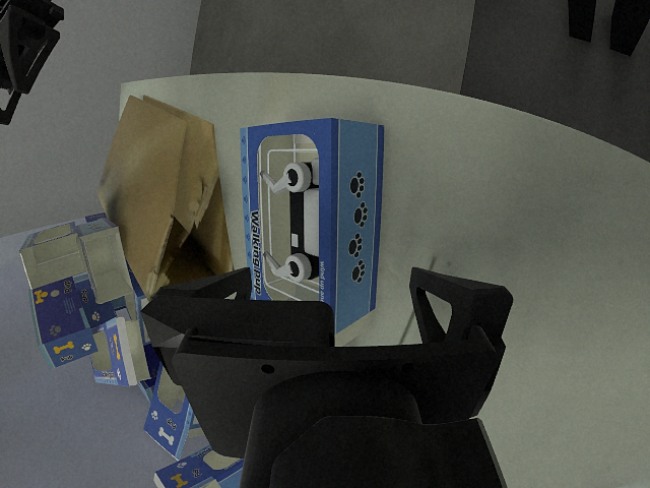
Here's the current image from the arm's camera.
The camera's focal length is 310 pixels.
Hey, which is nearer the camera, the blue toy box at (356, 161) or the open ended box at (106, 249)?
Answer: blue toy box
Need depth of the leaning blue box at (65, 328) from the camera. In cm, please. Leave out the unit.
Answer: 42.5
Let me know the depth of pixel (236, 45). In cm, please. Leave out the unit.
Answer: 150.8
